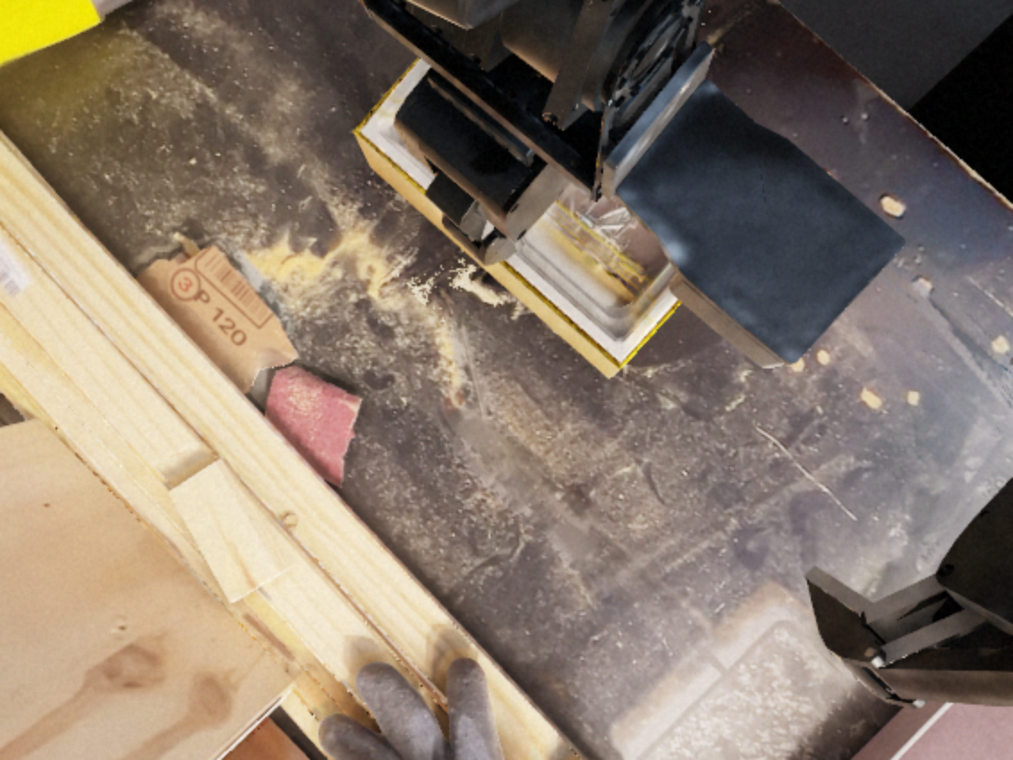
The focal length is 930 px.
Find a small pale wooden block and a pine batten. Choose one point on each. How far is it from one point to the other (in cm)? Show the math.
Small pale wooden block: at (224, 542), depth: about 46.0 cm
Pine batten: at (126, 388), depth: about 48.2 cm
Difference in the image plane: about 9.5 cm
Depth difference = 48.2 - 46.0 = 2.2 cm
Total distance = sqrt(difference in the image plane^2 + depth difference^2) = sqrt(9.5^2 + 2.2^2) = 9.8 cm
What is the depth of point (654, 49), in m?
0.219
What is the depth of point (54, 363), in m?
0.488
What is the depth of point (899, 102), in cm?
106.1
